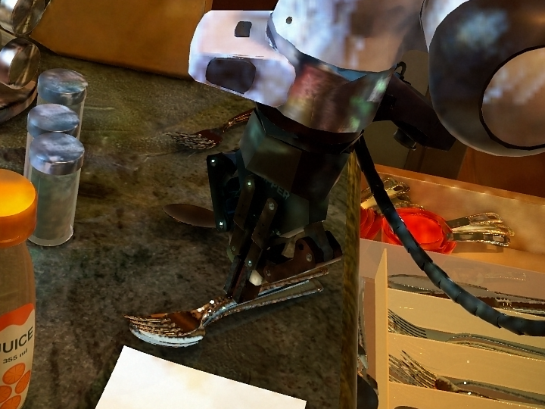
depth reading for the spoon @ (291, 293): 0.975m
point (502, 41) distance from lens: 0.611m
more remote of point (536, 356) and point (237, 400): point (536, 356)
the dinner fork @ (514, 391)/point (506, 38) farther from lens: the dinner fork @ (514, 391)
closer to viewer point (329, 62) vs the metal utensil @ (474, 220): point (329, 62)
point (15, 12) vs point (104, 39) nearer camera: point (15, 12)
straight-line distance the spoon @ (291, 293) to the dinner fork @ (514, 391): 0.306m
